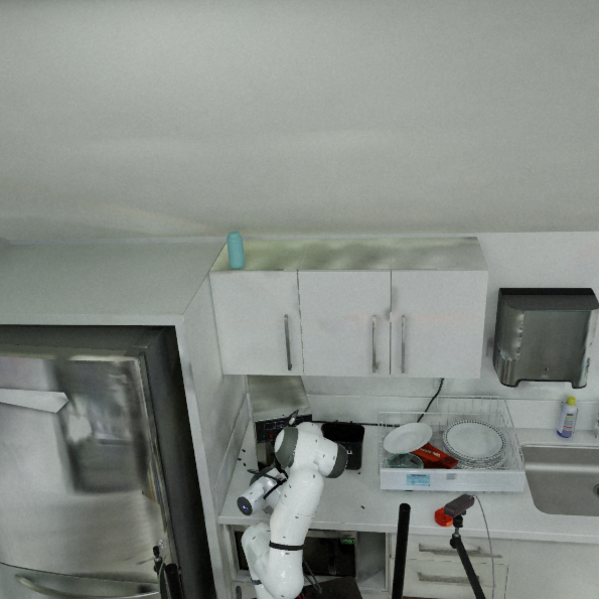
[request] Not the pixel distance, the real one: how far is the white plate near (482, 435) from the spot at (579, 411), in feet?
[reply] ~1.5 ft.
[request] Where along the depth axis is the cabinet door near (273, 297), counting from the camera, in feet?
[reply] ~7.8 ft.
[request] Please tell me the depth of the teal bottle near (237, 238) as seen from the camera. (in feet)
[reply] ~7.6 ft.
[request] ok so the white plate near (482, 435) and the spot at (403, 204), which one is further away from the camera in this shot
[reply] The white plate near (482, 435).
